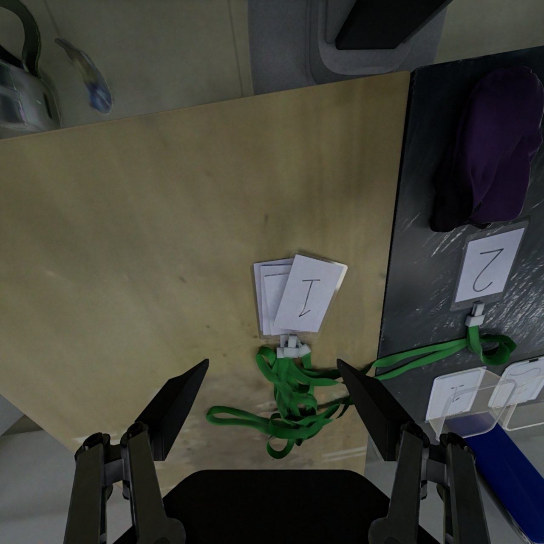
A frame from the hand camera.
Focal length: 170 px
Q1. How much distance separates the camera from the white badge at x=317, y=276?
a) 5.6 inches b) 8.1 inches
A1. b)

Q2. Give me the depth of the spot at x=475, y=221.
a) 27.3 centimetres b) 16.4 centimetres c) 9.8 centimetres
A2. b)

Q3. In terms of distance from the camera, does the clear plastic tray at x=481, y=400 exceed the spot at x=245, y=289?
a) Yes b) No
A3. a)

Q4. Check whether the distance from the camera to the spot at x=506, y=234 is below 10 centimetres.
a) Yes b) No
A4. b)

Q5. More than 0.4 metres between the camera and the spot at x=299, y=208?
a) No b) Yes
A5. a)

